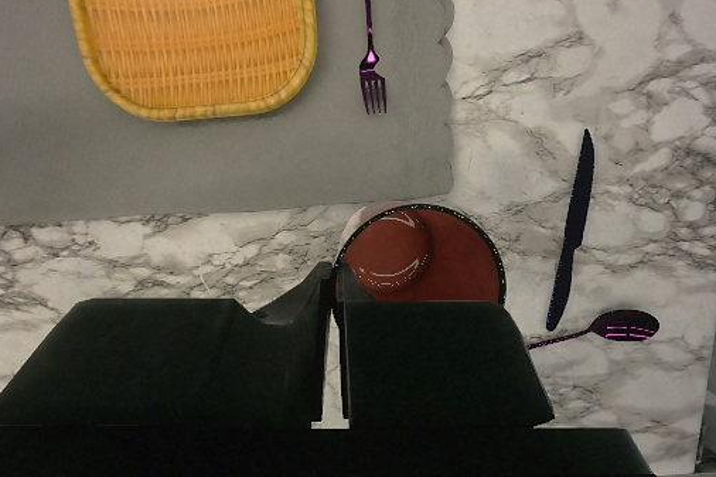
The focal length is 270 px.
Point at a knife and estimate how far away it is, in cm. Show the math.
Position in the image: (575, 237)
Endpoints: (554, 329), (592, 138)
Span in the image = sqrt((592 - 554)^2 + (329 - 138)^2) = 195 px
True span: about 20.6 cm
Distance from the camera = focal length * true span / span in the image = 270 * 20.6 / 195 = 28.5 cm
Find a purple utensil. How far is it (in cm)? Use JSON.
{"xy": [623, 320], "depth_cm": 29.6}
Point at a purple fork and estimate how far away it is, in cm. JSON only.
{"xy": [365, 75], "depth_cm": 25.3}
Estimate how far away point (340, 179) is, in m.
0.269
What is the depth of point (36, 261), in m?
0.284
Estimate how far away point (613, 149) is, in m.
0.272
